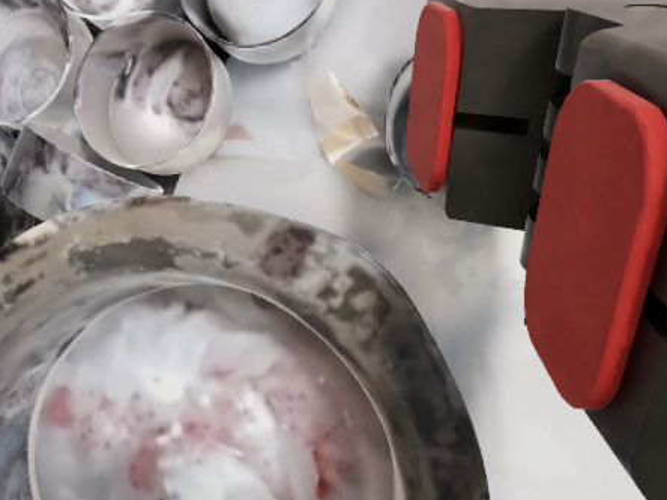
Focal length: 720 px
What's the z-distance of the spot at pixel (77, 355) from the camera? ~0.193 meters
Looking at this photo, is the spot at pixel (648, 195) or the spot at pixel (59, 442) farther from where the picture was taken? the spot at pixel (59, 442)
Tell me whether the spot at pixel (591, 120) is closer to the camera than the spot at pixel (550, 84). yes
Checking: how far is the spot at pixel (149, 116) from my camera right now? ~0.211 meters
Please verify whether the lens is less than 0.4 meters from the spot at pixel (41, 421). yes
